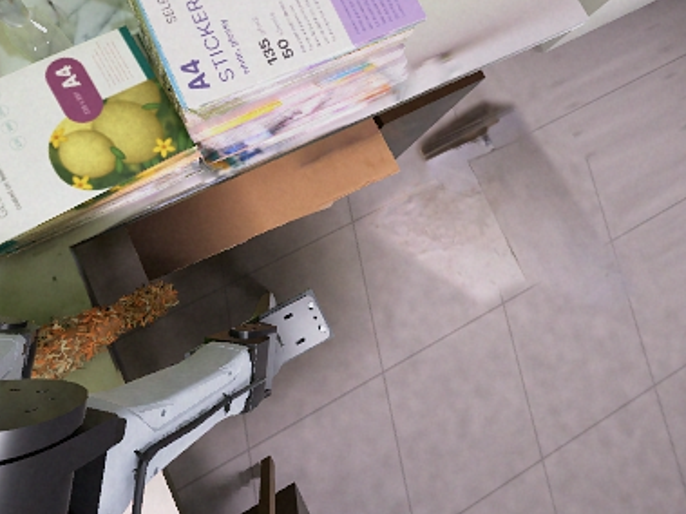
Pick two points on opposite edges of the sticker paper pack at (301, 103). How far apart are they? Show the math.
Real size ≈ 30.9 cm
Endpoints: (202, 147), (405, 59)
Apparent size = √((405 - 202)² + (147 - 59)²) = 221 px
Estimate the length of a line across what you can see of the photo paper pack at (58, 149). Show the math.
Real size ≈ 21.9 cm
Endpoints: (18, 69), (84, 200)
Apparent size = √((84 - 18)² + (200 - 69)²) = 147 px
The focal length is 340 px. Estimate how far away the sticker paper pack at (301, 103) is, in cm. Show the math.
Depth = focal length × real size / apparent size = 340 × 30.9 / 221 = 47.5 cm
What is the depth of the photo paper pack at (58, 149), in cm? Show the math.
Depth = focal length × real size / apparent size = 340 × 21.9 / 147 = 50.7 cm
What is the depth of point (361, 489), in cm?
131.2
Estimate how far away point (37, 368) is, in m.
0.44
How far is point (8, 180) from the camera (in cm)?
46.5
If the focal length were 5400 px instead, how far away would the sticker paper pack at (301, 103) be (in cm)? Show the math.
Depth = focal length × real size / apparent size = 5400 × 30.9 / 221 = 755.0 cm
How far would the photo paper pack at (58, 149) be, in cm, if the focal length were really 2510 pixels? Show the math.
Depth = focal length × real size / apparent size = 2510 × 21.9 / 147 = 373.9 cm
